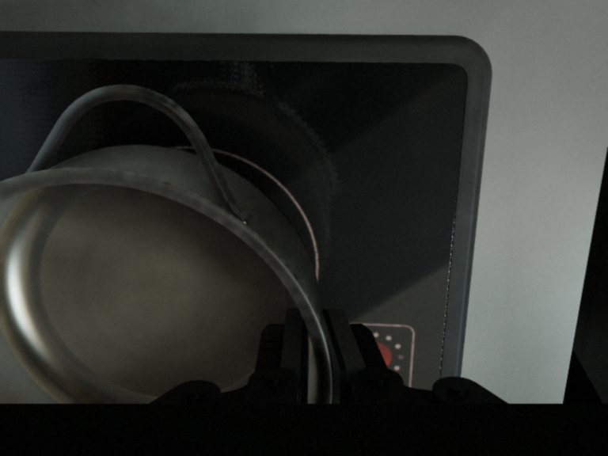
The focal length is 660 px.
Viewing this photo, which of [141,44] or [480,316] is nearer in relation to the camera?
[141,44]

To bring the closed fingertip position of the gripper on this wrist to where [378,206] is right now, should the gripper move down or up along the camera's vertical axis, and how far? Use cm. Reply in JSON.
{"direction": "up", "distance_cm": 4.3}

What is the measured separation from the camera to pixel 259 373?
162 millimetres

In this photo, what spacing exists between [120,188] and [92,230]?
0.061 ft

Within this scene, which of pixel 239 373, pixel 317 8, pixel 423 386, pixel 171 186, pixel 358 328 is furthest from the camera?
pixel 423 386

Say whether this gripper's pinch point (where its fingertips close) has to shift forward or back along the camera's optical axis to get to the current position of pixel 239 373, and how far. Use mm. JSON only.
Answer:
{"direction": "forward", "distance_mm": 41}

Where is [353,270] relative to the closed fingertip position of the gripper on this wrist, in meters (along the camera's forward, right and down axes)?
(0.048, 0.014, -0.020)

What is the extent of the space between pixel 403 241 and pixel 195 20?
0.10m

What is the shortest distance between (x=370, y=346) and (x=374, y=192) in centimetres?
6.8

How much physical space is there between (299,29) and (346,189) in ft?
0.19

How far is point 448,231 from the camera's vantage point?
0.781 ft

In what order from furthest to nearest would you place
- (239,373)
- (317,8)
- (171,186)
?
(239,373) → (317,8) → (171,186)

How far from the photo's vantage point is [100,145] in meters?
0.24

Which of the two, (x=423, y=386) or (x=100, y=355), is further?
(x=423, y=386)

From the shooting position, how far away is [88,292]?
231mm

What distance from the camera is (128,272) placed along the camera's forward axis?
22.7 centimetres

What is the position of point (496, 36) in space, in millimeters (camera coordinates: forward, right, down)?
(215, 63, -62)

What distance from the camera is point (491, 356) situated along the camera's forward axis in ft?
0.85

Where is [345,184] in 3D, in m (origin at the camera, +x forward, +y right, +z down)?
(0.234, 0.015, -0.015)

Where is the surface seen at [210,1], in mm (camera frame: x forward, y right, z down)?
(218, -31, -75)

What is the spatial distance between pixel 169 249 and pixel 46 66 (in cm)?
7.6

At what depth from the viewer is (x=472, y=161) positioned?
22.8 centimetres

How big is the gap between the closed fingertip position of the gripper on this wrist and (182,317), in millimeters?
58

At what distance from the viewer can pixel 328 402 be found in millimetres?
179

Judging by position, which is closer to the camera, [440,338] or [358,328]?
[358,328]

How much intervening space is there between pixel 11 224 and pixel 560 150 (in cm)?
18.6

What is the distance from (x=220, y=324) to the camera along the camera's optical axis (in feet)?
0.76
